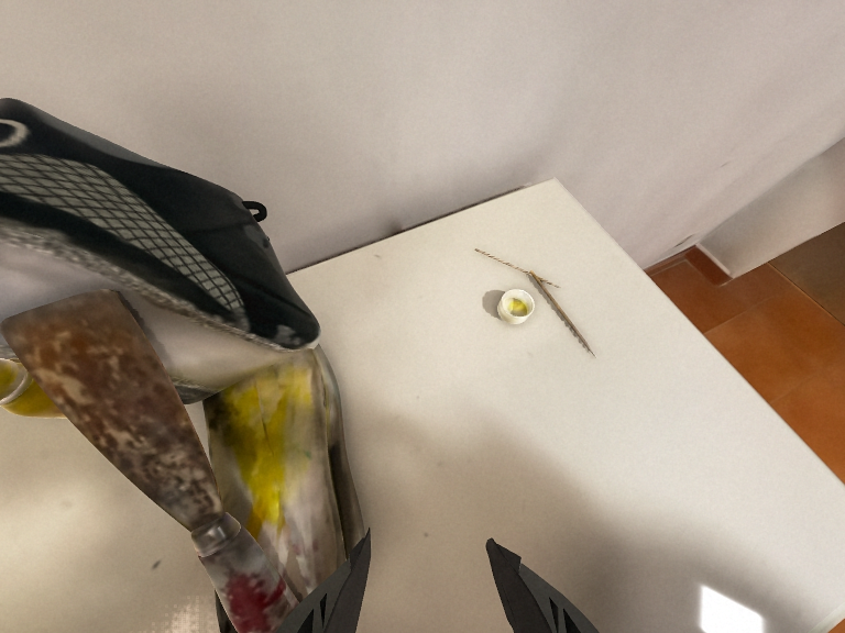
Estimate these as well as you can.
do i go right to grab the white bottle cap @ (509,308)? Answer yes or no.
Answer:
Yes.
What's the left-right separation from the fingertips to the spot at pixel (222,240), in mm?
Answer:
Left 121 millimeters.
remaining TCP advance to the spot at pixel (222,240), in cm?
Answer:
5.4 centimeters.
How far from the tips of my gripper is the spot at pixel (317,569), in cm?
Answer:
11.7 centimeters.
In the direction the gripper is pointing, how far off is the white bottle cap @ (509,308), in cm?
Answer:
17.0 centimeters.
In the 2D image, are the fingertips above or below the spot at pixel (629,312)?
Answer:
Below.
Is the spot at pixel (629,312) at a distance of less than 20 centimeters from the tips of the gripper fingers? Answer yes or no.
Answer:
No.
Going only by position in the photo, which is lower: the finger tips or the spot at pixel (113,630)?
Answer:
The spot at pixel (113,630).
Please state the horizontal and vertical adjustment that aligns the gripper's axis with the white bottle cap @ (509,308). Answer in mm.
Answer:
Right 82 millimeters, up 92 millimeters.
